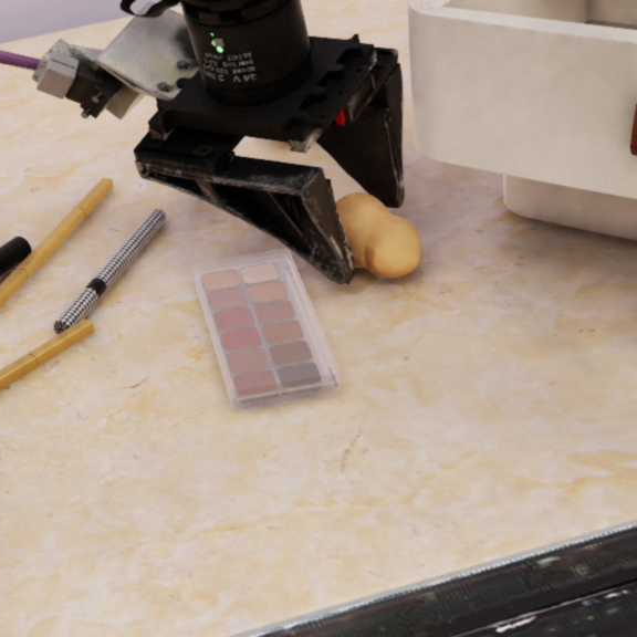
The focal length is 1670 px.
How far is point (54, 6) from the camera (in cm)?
125.7
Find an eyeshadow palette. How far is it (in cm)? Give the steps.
Position in the image: (239, 313)
Edges: (213, 345), (316, 314)
Apparent span = sqrt((316 - 213)^2 + (345 - 314)^2) = 108 px
Real span ≈ 5.5 cm
Distance = focal length * real span / apparent span = 1670 * 5.5 / 108 = 85.0 cm
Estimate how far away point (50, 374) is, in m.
0.84
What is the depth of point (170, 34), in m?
0.89
